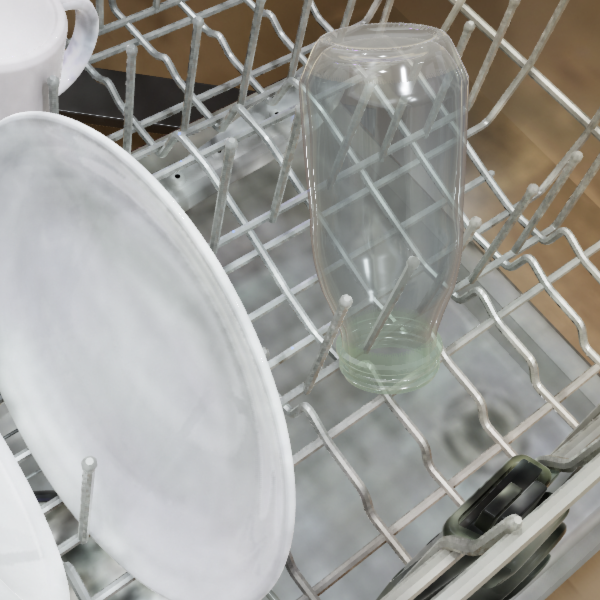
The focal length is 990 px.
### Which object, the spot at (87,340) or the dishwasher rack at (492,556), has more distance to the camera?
The spot at (87,340).

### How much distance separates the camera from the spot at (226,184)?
Roughly 45.9 cm.

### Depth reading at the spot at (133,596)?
Roughly 59.7 cm.

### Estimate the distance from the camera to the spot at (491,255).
Roughly 52.8 cm.

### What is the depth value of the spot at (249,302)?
Roughly 98.3 cm.

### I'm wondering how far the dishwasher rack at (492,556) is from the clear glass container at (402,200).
Roughly 18.2 cm.

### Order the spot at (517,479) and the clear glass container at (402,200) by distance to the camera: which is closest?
The spot at (517,479).

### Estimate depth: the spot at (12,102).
Roughly 46.4 cm.

